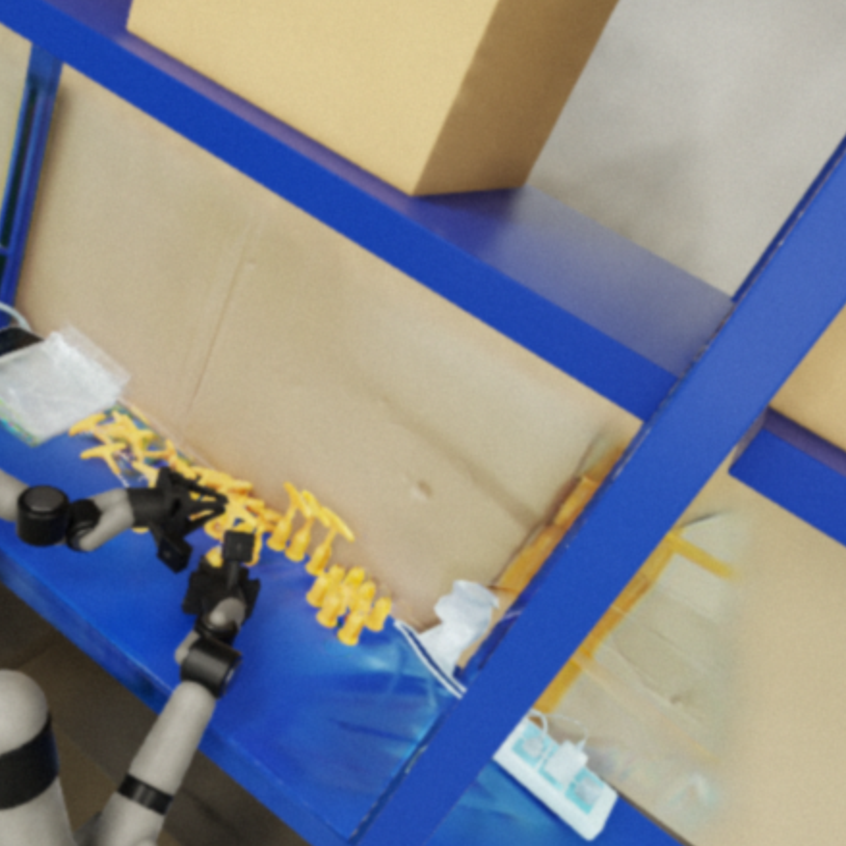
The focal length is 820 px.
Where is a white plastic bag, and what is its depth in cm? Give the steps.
Location: (457, 633)
Endpoints: (435, 606), (478, 639)
Span in the image = √((478 − 435)² + (639 − 606)²) = 54 px
Physical span ≈ 8.6 cm
Distance from the camera = focal length × physical span / span in the image = 820 × 8.6 / 54 = 130.6 cm
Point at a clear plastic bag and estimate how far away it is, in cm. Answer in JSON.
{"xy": [78, 392], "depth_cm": 150.3}
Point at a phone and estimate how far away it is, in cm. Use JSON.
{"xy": [8, 345], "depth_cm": 151.9}
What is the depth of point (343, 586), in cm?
130.1
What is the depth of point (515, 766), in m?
1.181
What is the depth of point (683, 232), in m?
1.344
